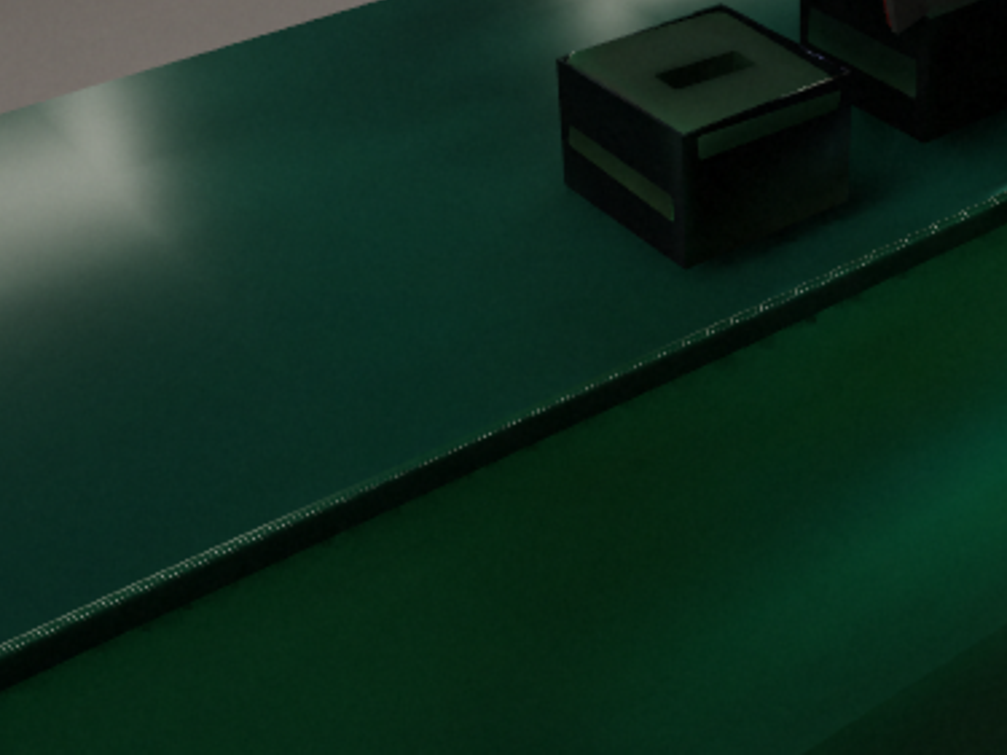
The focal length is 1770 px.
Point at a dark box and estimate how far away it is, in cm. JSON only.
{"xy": [707, 194], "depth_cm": 84.8}
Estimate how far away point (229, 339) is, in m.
0.82
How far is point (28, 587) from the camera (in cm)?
67.8
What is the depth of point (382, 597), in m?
0.69
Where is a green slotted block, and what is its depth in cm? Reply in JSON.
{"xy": [737, 73], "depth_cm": 88.4}
